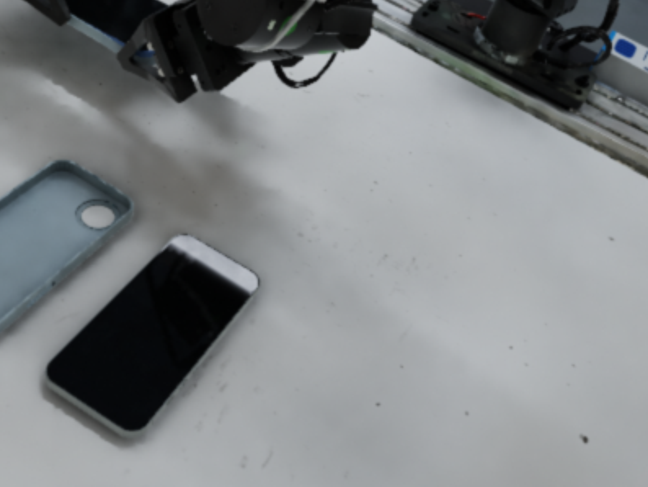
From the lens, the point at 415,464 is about 47.9 centimeters away.
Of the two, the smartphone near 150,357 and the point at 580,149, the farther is the point at 580,149.
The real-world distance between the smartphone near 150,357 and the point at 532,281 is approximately 30.7 centimeters.
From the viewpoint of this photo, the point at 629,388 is 56.3 centimeters away.
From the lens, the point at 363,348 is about 52.6 centimeters away.
